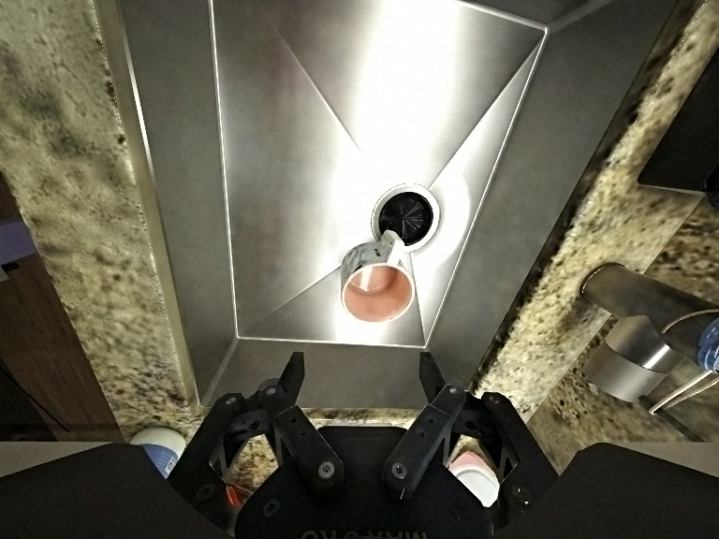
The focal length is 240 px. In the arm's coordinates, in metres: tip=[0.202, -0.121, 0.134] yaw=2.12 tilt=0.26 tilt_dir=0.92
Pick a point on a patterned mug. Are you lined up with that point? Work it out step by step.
Patterned mug: at (380, 300)
Spot straight below the gripper: (346, 246)
Offset right in the picture ~ 0.053 m
Offset up in the picture ~ -0.085 m
Picture right, in the arm's axes = (cos(yaw), sin(yaw)) = (cos(2.12), sin(2.12)) = (-0.522, 0.853)
Picture up, in the arm's axes = (-sin(yaw), cos(yaw)) = (-0.853, -0.522)
Move = offset right * picture right + offset up * picture up = 0.053 * (-0.522, 0.853) + (-0.085) * (-0.853, -0.522) = (0.045, 0.090) m
Goal = tip + move = (0.202, -0.121) + (0.045, 0.090) = (0.247, -0.031) m
Length of the move = sqrt(0.045**2 + 0.090**2) = 0.101 m
Lined up (within 0.02 m)? 0.101 >= 0.02, so no
